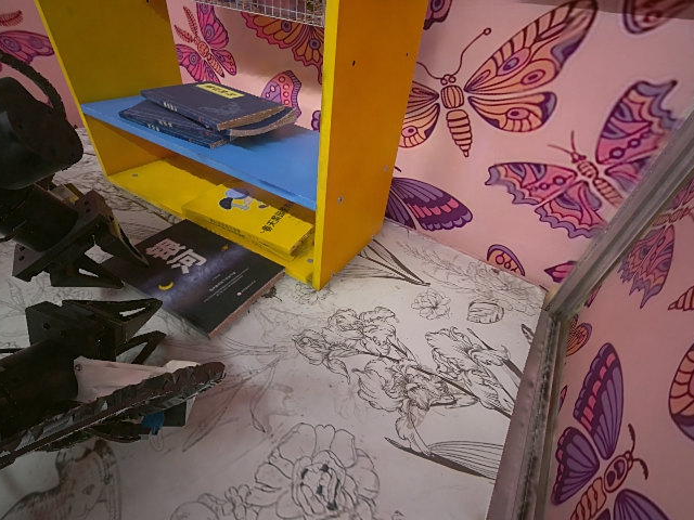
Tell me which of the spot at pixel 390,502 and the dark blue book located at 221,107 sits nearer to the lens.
the spot at pixel 390,502
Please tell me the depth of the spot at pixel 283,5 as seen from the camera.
40.4 cm
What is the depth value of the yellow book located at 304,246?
51.2 cm
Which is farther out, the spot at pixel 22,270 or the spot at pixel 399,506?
the spot at pixel 22,270
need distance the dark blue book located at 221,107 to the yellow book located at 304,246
23.8 cm
